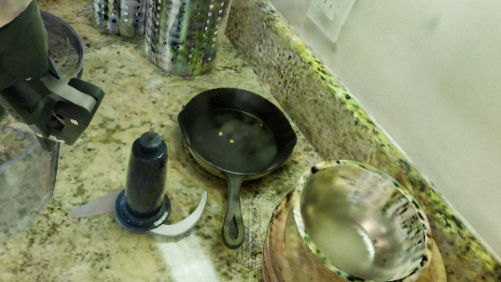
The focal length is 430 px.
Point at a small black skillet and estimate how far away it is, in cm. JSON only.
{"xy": [225, 143], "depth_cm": 59.9}
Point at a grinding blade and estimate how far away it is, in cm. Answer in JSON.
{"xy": [146, 164], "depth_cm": 41.4}
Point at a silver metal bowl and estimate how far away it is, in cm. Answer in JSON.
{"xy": [342, 201], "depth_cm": 46.9}
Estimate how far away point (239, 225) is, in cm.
48.8
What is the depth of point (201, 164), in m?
0.56
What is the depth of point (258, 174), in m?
0.54
